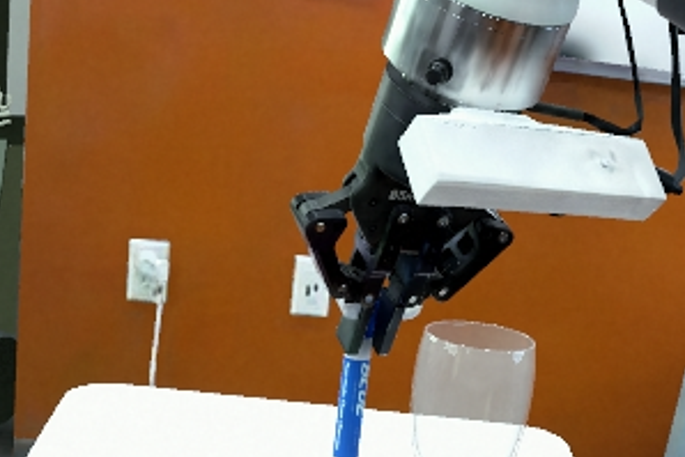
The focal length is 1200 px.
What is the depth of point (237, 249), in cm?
227.6
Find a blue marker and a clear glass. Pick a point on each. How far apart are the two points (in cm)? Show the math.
Blue marker: pixel (348, 407), depth ≈ 72.6 cm
Clear glass: pixel (472, 389), depth ≈ 82.9 cm
Offset in the image plane ≈ 8.0 cm
Depth offset = 82.9 - 72.6 = 10.3 cm
Distance = sqrt(offset in the image plane^2 + depth offset^2) = sqrt(8.0^2 + 10.3^2) = 13.0 cm
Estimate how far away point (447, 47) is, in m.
0.567
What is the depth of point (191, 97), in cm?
218.3
